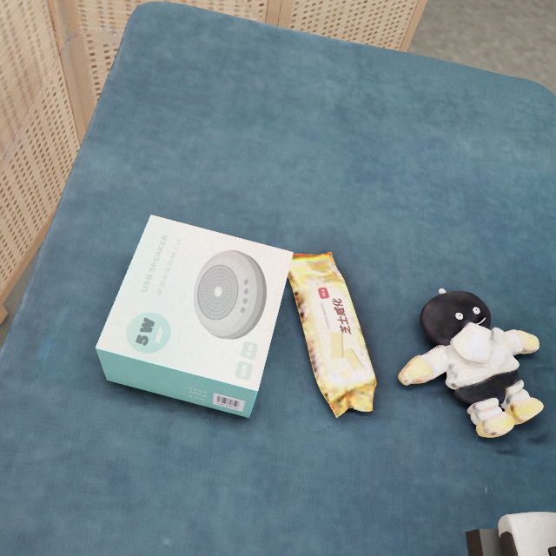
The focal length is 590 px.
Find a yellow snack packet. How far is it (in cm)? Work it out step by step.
Pixel: (322, 305)
Opposite edges: (308, 254), (355, 409)
Size in pixels = sqrt((355 - 308)^2 + (409 - 254)^2) = 162 px
Actual size ≈ 20.1 cm
Distance = focal length * actual size / size in pixels = 590 * 20.1 / 162 = 73.2 cm
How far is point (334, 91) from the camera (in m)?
0.909
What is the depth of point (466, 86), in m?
0.956
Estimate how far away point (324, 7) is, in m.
1.495
